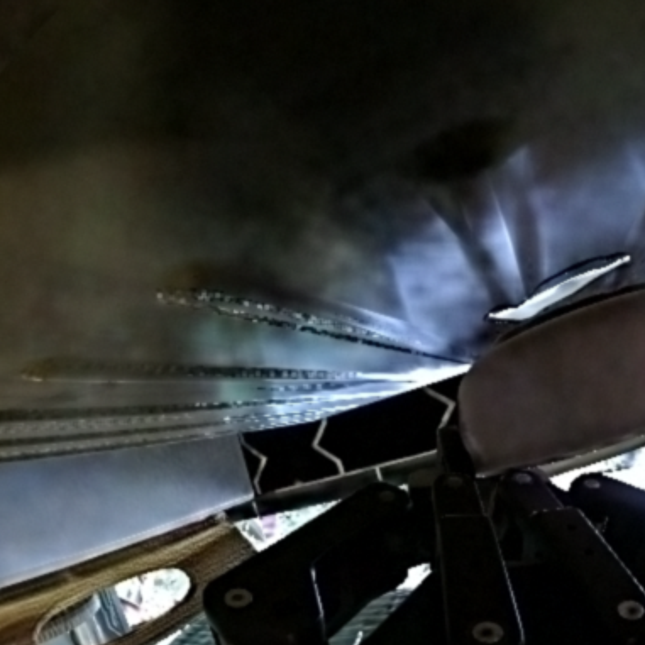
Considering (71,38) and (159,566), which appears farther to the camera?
(159,566)

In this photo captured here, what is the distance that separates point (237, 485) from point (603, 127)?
406 mm

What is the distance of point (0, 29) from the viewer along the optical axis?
14 mm

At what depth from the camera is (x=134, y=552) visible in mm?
298

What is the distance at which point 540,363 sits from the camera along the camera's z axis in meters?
0.113

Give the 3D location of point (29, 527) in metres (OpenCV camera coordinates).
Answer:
(-0.161, 0.103, 0.204)

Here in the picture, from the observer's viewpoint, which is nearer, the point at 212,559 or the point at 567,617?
the point at 567,617

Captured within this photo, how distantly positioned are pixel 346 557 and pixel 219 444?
1.041ft

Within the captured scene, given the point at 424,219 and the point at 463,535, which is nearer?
the point at 424,219

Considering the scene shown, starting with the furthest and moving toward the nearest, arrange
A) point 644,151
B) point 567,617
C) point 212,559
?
point 212,559 → point 567,617 → point 644,151

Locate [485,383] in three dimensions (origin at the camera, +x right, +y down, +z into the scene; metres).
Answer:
(0.046, 0.017, 0.129)

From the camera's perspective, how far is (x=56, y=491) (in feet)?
0.757

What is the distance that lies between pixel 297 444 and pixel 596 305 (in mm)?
408

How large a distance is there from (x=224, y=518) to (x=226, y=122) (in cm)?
42.9

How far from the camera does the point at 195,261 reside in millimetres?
42

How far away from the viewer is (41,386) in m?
0.064

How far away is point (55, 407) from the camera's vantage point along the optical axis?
78mm

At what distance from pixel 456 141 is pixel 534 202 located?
0.020 metres

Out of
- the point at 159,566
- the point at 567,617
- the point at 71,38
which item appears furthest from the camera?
the point at 159,566

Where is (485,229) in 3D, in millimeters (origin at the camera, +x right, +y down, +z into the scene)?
(18, -10, 49)

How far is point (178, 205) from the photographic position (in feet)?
0.107

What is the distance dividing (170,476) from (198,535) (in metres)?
0.076

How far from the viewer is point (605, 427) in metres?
0.095
